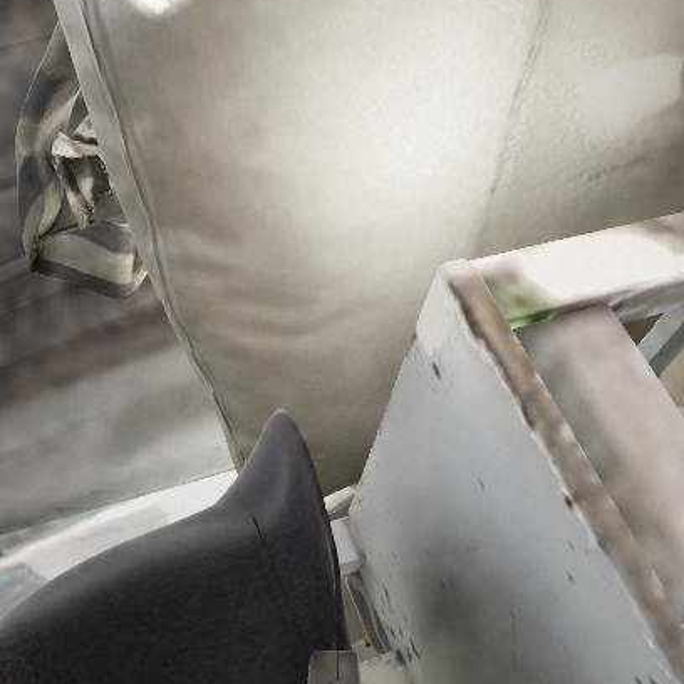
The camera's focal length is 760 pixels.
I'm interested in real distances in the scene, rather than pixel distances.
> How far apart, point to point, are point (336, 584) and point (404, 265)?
295 mm.
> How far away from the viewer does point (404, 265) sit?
467 mm.
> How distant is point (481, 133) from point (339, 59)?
101 mm.
